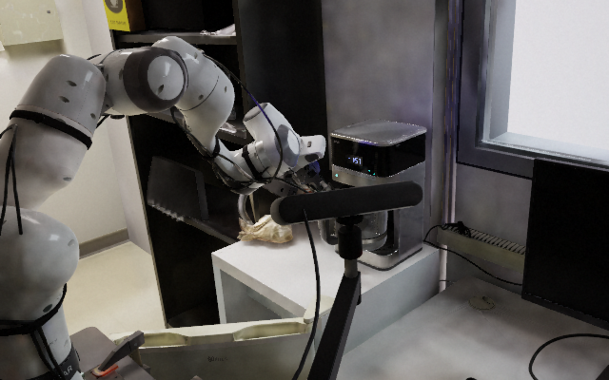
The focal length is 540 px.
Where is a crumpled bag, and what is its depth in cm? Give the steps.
Pixel: (264, 225)
Edges: (240, 227), (291, 229)
Span in pixels = √((291 - 240)² + (229 - 227)²) = 51 px
Actual span ≈ 15.7 cm
Depth = focal length × actual span / span in pixels = 540 × 15.7 / 51 = 166.2 cm
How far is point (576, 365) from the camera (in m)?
1.274
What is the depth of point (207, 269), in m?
2.779
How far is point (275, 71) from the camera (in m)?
1.647
